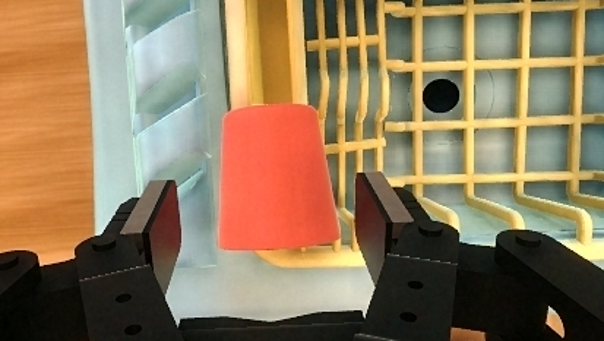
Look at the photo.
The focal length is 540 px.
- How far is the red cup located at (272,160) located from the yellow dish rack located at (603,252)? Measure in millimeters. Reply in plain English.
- Around 135 millimeters, point to point.
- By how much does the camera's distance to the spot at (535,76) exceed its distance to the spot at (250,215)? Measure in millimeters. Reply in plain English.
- 94 millimeters more distance.
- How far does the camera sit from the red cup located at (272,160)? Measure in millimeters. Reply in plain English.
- About 172 millimeters from the camera.
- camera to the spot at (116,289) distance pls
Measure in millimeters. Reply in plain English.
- 86 millimeters.
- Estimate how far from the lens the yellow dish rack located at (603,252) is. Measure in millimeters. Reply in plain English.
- The depth is 211 millimeters.
